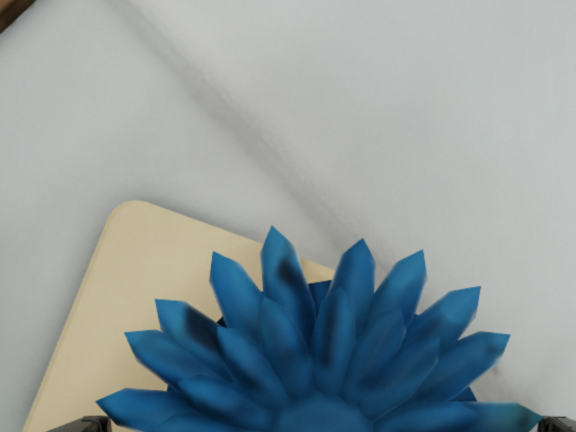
The vector from the surface at (448, 312) to the surface at (267, 337) has a length of one inch.
The range from the camera to the surface at (281, 412) is four inches.
The blue flower at (410, 370) is at a depth of four inches.
Checking the surface at (77, 357) against the surface at (178, 367), the farther from the camera turns out to be the surface at (77, 357).
